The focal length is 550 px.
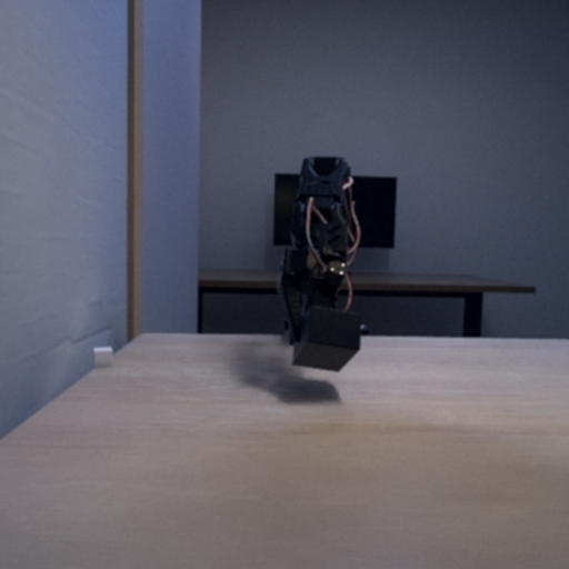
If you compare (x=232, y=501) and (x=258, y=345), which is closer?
(x=232, y=501)

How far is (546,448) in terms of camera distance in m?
0.415

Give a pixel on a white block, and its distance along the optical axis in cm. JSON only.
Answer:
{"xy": [100, 358], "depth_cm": 63.0}

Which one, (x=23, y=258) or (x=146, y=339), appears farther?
(x=146, y=339)

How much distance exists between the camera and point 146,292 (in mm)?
1236

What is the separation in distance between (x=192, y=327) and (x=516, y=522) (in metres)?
1.792

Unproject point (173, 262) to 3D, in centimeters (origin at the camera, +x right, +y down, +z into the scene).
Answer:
(-31.8, -6.2, 159.3)

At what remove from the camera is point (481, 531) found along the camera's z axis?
0.962 feet

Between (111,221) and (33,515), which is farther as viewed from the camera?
(111,221)

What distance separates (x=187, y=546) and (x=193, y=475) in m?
0.082

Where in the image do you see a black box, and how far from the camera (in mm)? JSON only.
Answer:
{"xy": [328, 352], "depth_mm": 528}

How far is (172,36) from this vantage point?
4.899 feet

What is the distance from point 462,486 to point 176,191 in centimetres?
138.4

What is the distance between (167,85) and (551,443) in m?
1.294

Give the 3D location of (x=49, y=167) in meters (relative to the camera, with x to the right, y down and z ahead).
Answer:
(-0.267, -0.133, 0.628)

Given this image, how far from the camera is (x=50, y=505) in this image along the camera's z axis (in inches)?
12.21

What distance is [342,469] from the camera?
0.368 meters

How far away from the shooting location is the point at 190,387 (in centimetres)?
55.7

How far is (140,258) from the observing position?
1036 mm
